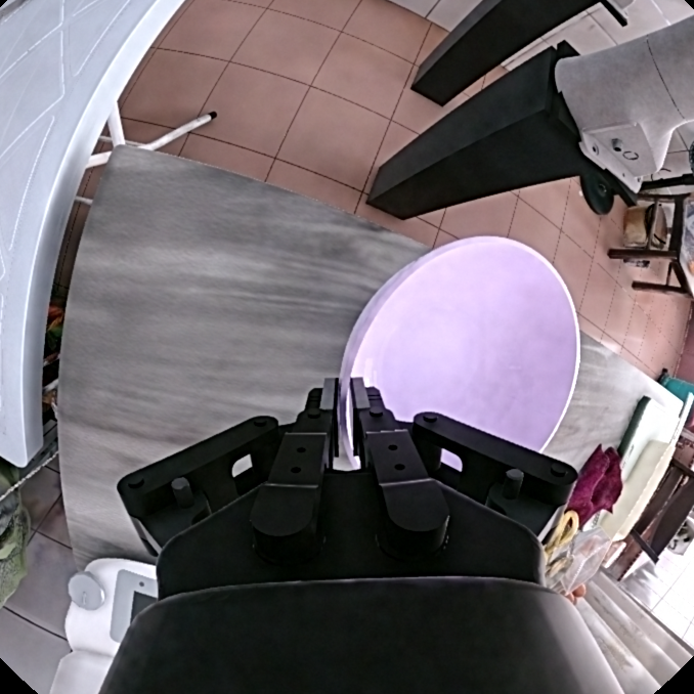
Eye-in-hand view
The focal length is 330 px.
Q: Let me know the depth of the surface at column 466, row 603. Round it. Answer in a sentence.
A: Its depth is about 2 cm.
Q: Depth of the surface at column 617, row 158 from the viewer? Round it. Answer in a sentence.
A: It's about 28 cm away.
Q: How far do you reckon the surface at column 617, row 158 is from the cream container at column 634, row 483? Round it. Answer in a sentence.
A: I'd say 59 cm.
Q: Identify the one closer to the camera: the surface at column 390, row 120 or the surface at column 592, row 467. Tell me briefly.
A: Looks like the surface at column 592, row 467.
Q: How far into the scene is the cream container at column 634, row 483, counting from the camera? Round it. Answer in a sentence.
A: It's roughly 43 cm from the lens.
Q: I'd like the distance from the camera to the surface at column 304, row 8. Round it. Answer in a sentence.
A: The camera is 73 cm from the surface at column 304, row 8.
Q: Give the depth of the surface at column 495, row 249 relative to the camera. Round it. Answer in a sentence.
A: The camera is 15 cm from the surface at column 495, row 249.
